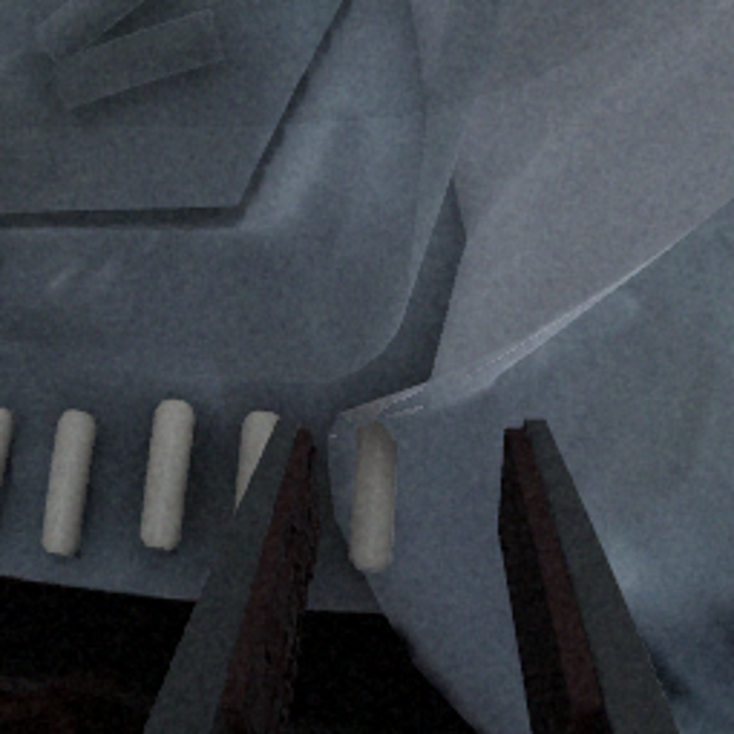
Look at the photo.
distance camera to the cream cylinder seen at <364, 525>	0.138m
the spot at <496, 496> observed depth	0.146m
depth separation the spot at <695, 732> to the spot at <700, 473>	0.027m
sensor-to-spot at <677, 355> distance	0.156m
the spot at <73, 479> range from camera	0.145m
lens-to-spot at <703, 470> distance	0.146m
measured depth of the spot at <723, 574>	0.136m
